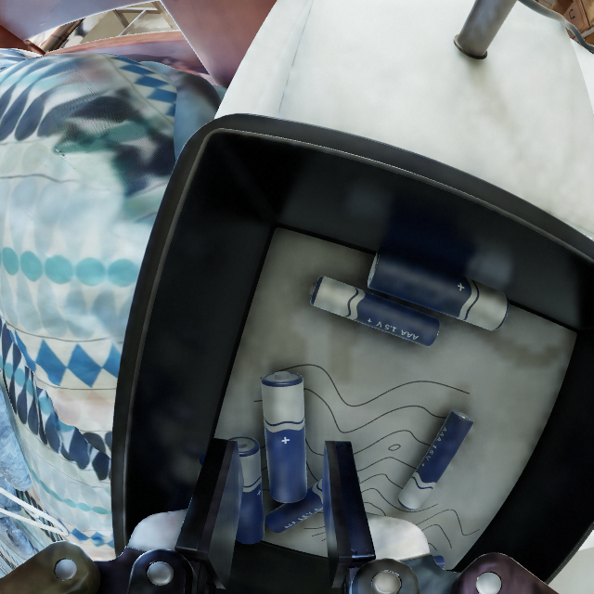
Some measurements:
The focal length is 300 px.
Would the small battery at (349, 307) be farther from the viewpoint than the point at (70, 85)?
no
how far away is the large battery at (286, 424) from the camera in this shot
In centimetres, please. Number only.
9.2
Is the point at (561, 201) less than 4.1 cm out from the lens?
no
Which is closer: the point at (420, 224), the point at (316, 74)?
point at (420, 224)
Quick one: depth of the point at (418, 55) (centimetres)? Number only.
8.9
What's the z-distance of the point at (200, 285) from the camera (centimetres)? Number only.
7.8
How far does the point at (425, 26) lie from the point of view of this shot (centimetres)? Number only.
8.8
